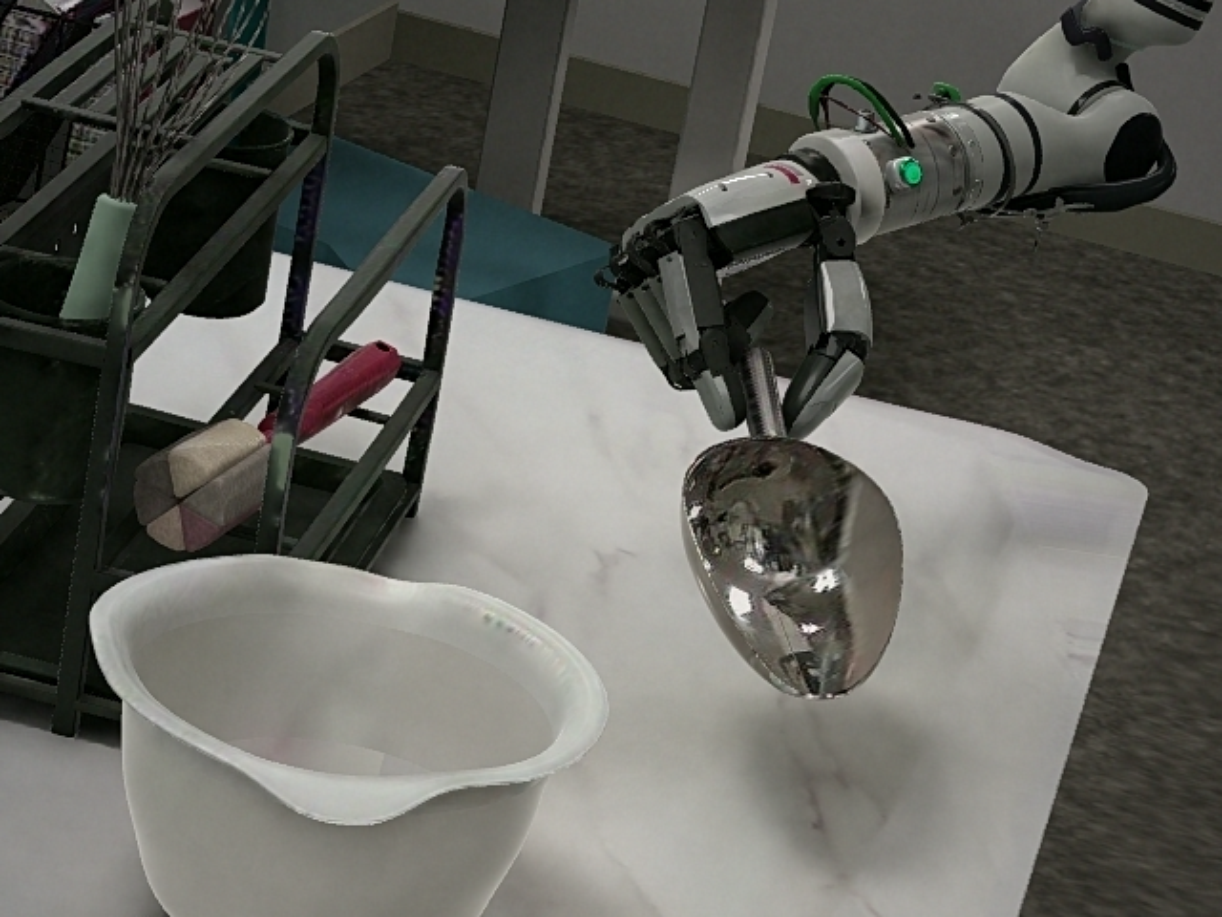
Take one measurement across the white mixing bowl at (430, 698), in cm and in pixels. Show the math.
Physical span ≈ 19.0 cm
Opposite edges: (122, 735), (601, 735)
Span in pixels = 601 - 122 = 479 px
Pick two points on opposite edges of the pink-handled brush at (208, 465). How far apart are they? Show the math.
Physical span ≈ 4.8 cm
Opposite edges: (189, 433), (242, 521)
Span in pixels = √((242 - 189)² + (521 - 433)²) = 103 px
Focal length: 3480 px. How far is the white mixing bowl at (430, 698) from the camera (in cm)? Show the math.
Depth = focal length · physical span / span in pixels = 3480 · 19.0 / 479 = 138.0 cm
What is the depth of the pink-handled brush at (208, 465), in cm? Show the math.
Depth = focal length · physical span / span in pixels = 3480 · 4.8 / 103 = 162.2 cm
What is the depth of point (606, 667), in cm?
175.5
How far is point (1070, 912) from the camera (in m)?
3.115
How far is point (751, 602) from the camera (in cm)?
164.7
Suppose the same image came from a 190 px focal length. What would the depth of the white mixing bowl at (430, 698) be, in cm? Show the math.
Depth = focal length · physical span / span in pixels = 190 · 19.0 / 479 = 7.5 cm
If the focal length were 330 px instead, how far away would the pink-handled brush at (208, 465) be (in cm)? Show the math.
Depth = focal length · physical span / span in pixels = 330 · 4.8 / 103 = 15.4 cm
